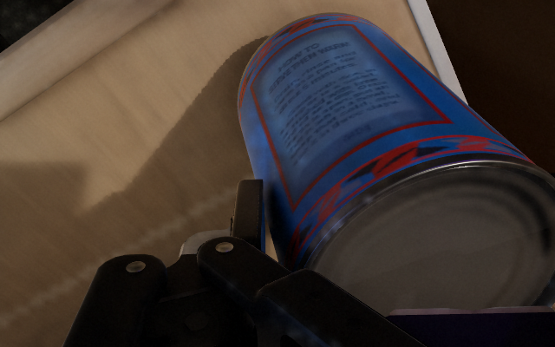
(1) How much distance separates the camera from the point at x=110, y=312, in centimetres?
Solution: It's about 9.6 centimetres away.
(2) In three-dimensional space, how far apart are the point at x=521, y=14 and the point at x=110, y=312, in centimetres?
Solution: Looks like 45.7 centimetres.
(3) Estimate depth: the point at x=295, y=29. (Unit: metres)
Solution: Depth: 0.197 metres.
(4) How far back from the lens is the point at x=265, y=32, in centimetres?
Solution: About 23.0 centimetres from the camera.
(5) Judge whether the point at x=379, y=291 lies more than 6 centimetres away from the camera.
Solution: yes
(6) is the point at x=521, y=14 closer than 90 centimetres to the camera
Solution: yes
